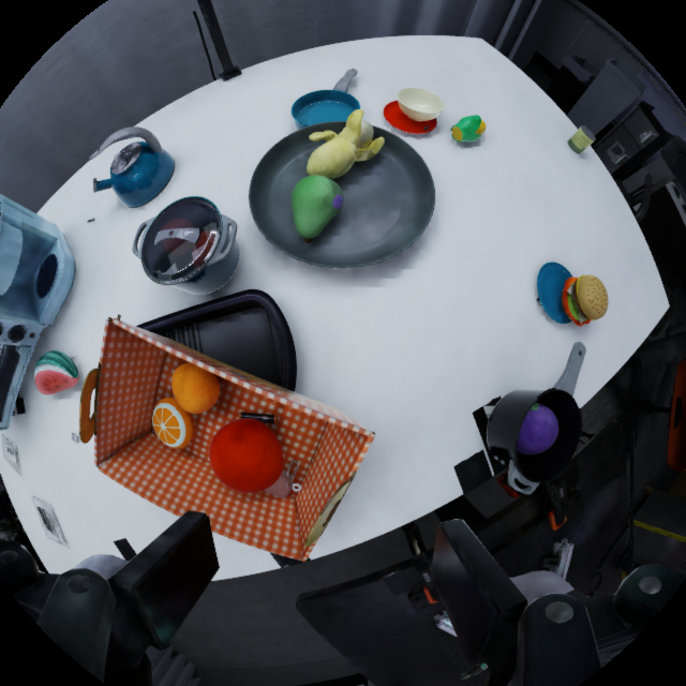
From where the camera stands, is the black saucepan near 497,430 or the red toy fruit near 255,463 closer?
the red toy fruit

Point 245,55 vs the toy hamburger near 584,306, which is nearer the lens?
the toy hamburger near 584,306

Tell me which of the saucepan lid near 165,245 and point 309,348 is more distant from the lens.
point 309,348

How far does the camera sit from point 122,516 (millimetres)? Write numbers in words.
three hundred thirty millimetres

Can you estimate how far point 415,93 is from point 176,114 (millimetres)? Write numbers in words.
four hundred seventy-seven millimetres

